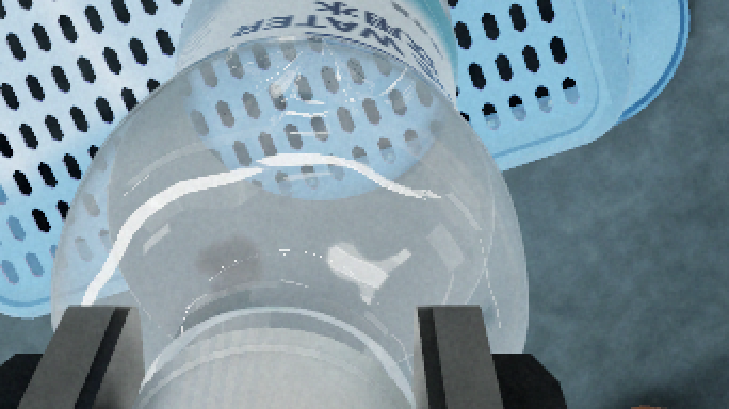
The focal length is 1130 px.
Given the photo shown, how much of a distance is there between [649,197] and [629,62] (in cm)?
11.8

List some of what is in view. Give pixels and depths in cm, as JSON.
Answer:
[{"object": "blue basket", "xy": [617, 73], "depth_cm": 29.8}]

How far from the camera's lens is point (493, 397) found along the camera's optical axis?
0.339 ft

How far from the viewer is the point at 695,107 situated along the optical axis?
40.6 centimetres

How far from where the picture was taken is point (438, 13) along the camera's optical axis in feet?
0.700

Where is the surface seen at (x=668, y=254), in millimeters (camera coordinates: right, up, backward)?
(115, -19, -431)

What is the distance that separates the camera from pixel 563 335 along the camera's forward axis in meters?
0.445

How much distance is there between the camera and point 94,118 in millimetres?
298

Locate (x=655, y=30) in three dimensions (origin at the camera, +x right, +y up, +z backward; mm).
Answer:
(101, 60, -390)

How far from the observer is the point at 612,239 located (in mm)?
428

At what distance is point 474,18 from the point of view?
288mm

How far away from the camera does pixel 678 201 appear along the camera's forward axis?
16.59 inches
